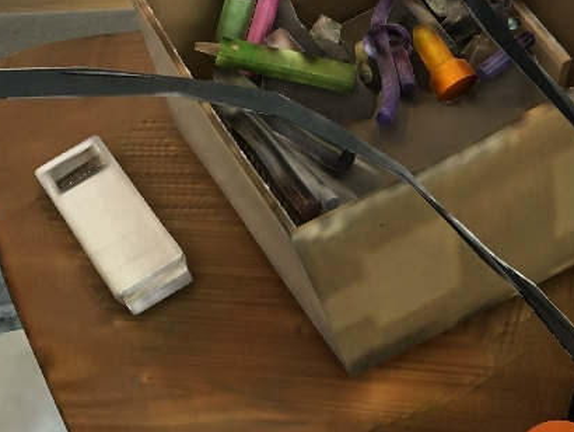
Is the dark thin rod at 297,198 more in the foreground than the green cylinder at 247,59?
Yes
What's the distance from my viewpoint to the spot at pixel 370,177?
48.8 centimetres
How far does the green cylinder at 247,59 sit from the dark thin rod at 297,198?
12.9 centimetres
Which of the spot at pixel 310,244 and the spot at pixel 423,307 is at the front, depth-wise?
The spot at pixel 310,244
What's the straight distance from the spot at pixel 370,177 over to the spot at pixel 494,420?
13.4 centimetres
